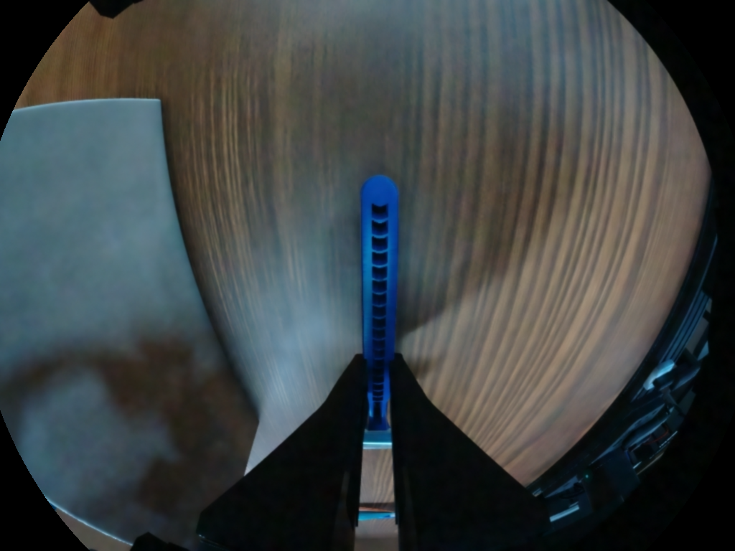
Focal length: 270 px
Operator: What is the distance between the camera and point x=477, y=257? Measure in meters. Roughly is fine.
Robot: Estimated at 0.10 meters.
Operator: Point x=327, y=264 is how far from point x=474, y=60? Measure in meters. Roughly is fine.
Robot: Approximately 0.09 meters.
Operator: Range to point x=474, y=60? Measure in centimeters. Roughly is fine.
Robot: Roughly 6 centimeters.
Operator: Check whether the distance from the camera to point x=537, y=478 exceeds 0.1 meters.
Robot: Yes.
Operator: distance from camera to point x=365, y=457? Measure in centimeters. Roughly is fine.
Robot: 17 centimeters or so.
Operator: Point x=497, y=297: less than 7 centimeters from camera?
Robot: No.
